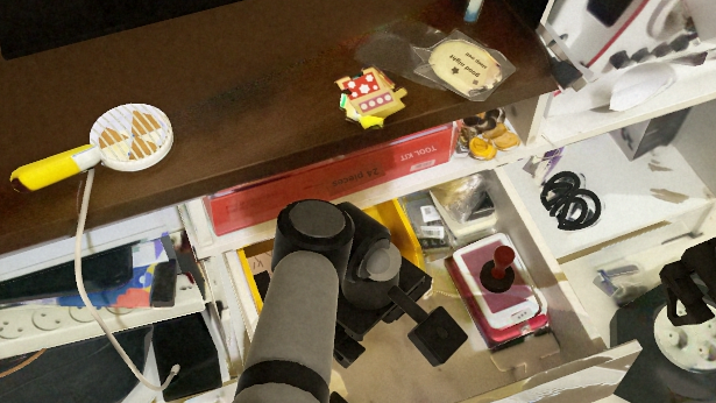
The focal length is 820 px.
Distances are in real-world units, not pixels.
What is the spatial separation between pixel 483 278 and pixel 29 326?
59.2 centimetres

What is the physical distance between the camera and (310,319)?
581 mm

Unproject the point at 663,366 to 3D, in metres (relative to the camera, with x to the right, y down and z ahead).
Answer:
(0.490, 0.265, 1.317)

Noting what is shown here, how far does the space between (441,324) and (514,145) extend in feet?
1.091

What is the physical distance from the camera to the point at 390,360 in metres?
1.043

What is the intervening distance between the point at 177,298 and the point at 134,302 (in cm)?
5.8

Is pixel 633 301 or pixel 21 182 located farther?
pixel 633 301

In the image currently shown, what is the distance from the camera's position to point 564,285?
3.282 ft

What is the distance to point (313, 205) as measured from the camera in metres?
0.676

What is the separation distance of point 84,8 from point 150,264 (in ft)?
1.142

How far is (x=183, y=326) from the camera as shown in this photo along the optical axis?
124.7cm

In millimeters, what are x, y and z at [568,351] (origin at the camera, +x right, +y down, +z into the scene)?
(266, 189, 1032)

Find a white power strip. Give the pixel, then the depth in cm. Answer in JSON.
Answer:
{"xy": [27, 326], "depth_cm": 106.2}

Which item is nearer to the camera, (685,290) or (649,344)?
(685,290)

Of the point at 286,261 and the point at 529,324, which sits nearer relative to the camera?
the point at 286,261

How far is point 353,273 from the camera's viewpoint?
713 mm

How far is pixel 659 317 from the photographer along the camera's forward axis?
1352 millimetres

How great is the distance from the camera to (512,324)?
105.1 centimetres
